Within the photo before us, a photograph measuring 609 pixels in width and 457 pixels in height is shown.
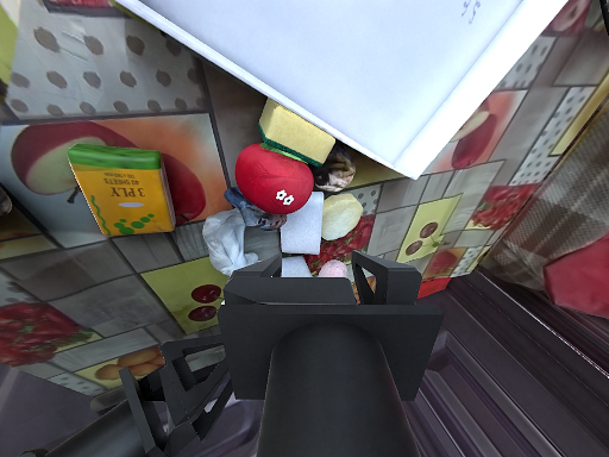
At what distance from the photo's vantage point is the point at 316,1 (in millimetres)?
154

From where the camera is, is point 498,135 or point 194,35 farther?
point 498,135

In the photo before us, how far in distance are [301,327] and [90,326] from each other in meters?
0.330

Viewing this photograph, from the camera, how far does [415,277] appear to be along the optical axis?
4.85 inches

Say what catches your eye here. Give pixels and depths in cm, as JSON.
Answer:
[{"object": "yellow tissue pack", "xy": [119, 207], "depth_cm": 17.4}, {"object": "yellow green scouring sponge", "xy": [275, 130], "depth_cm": 16.2}]

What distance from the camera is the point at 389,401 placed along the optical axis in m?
0.074

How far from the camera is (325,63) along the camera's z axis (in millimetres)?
181

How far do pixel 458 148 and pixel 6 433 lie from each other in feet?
3.840

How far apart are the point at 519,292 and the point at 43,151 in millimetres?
1024

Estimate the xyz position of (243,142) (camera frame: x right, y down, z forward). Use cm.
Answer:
(-5.7, -8.1, 20.0)

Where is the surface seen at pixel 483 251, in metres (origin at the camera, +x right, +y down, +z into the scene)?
(0.448, 0.058, 0.536)

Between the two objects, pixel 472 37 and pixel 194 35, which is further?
pixel 472 37

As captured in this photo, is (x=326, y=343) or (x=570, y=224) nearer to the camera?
(x=326, y=343)

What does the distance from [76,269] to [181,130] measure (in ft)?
0.598

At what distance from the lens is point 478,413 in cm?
57.2

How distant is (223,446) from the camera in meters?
0.531

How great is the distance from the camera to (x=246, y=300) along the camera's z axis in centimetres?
11.1

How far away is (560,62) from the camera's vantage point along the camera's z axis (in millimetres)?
280
